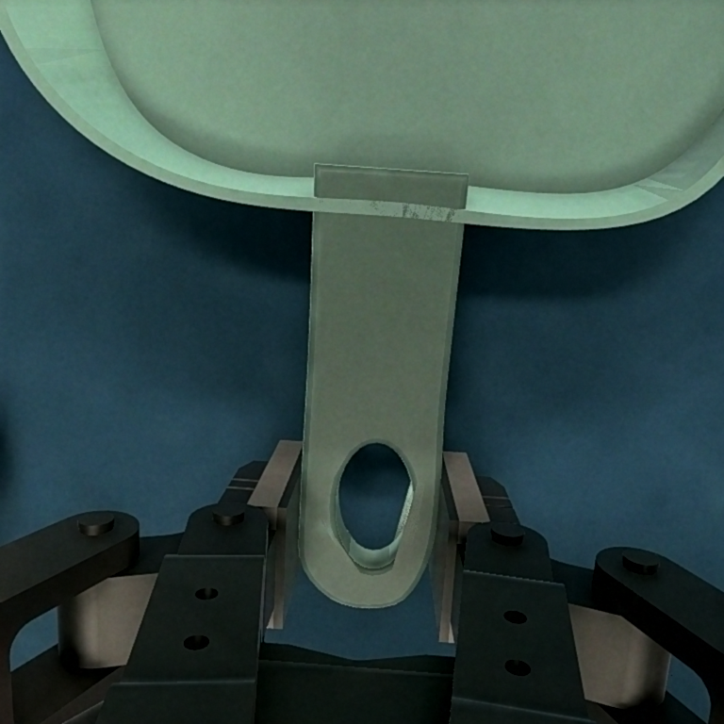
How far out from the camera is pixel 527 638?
7.4 cm

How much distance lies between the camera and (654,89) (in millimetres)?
131

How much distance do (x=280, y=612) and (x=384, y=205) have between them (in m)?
0.07

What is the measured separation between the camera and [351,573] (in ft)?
0.45

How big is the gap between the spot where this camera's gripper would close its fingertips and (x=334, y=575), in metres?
0.02

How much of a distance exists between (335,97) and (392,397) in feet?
0.19

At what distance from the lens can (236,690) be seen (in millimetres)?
60

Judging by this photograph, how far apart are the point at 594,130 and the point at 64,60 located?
0.10 m

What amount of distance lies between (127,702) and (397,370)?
7.9 centimetres

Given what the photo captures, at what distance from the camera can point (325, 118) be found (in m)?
0.14

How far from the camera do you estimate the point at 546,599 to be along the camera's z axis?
8.2 centimetres

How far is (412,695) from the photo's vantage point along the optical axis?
0.07m

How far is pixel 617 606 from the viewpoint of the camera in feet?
0.32

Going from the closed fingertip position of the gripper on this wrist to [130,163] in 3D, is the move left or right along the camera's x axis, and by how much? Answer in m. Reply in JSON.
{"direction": "left", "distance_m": 0.041}

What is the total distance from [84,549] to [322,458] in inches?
1.85

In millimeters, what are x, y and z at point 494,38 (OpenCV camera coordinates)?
(24, -59, 130)

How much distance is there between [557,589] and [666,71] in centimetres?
9.7

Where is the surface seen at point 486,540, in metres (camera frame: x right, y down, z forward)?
(0.019, 0.027, 0.107)

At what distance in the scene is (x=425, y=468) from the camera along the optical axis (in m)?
0.13

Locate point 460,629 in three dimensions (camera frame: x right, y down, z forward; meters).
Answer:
(0.010, 0.028, 0.075)

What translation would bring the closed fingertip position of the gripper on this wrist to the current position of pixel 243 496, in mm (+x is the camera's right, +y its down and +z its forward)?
(-23, -5, -18)
